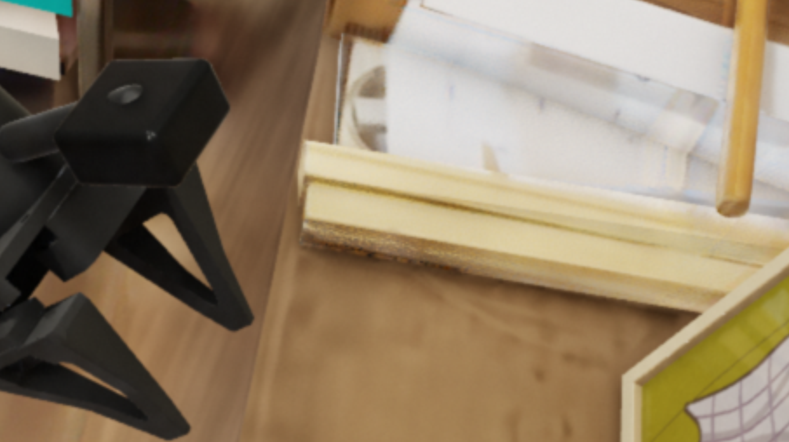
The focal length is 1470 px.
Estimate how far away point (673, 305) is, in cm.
74.2
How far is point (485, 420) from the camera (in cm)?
68.5
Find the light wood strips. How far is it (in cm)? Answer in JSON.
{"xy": [492, 211], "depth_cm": 73.2}
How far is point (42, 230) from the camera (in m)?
0.51
